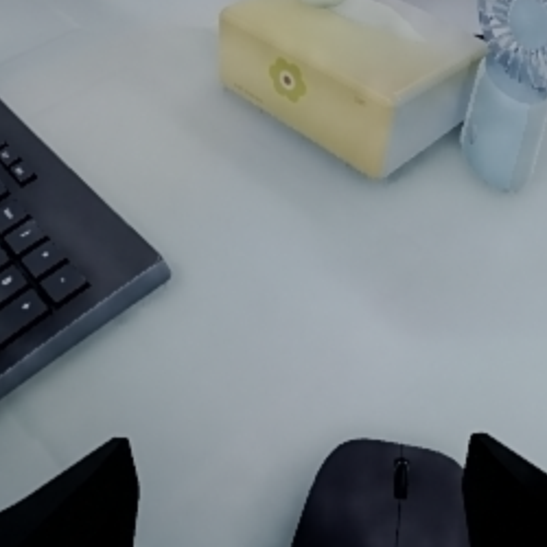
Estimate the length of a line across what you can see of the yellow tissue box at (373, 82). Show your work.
Real size: about 14.8 cm
Opposite edges: (225, 8), (458, 124)
Apparent size = sqrt((458 - 225)^2 + (124 - 8)^2) = 260 px
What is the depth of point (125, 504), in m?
0.105
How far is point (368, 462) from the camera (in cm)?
20.8
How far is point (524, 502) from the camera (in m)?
0.082
